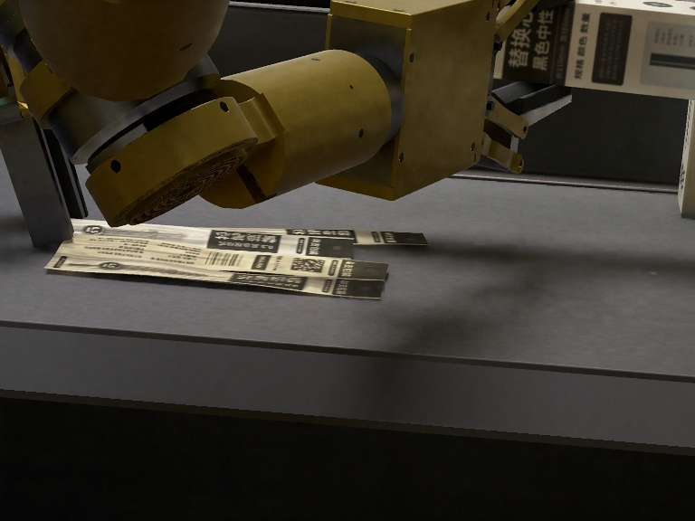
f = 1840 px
farthest of the spot at column 456, row 487 and the spot at column 651, row 58 = the spot at column 456, row 487
depth to the spot at column 300, row 412 = 0.848 m
range to the spot at column 351, row 233 = 1.036 m
Euclidean the spot at column 351, row 233–the spot at column 306, row 507 = 0.298 m
